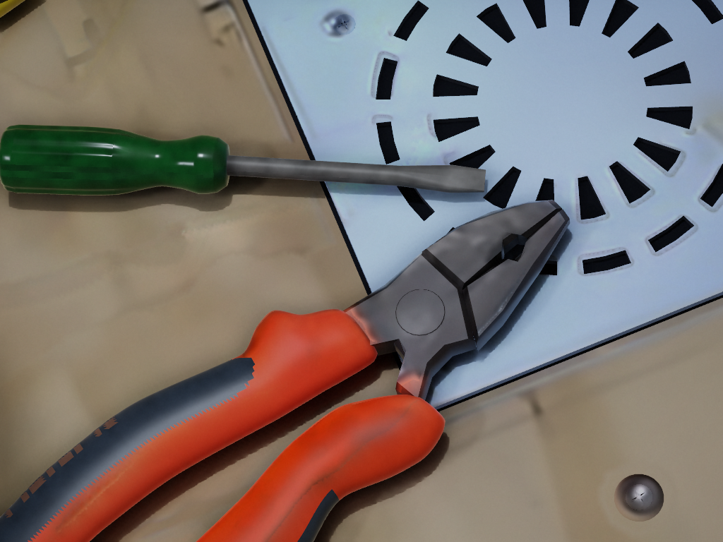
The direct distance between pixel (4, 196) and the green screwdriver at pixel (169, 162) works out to 0.057 m.
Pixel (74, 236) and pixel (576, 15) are 0.170 m apart.
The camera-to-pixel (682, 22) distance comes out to 0.793 m.
